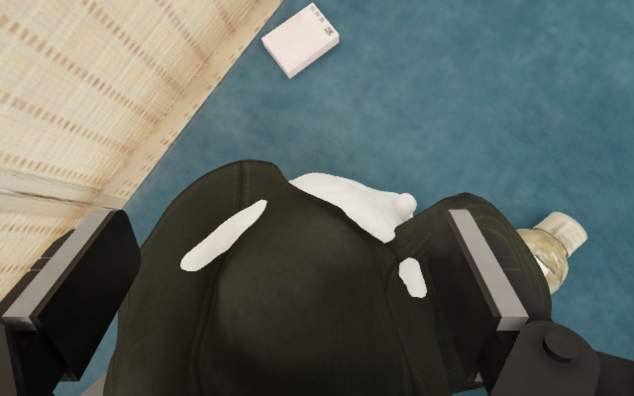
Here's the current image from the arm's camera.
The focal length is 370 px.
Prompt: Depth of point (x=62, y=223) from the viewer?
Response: ~0.641m

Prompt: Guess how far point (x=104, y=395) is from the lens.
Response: ~0.160m

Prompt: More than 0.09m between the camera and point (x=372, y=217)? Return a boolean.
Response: true

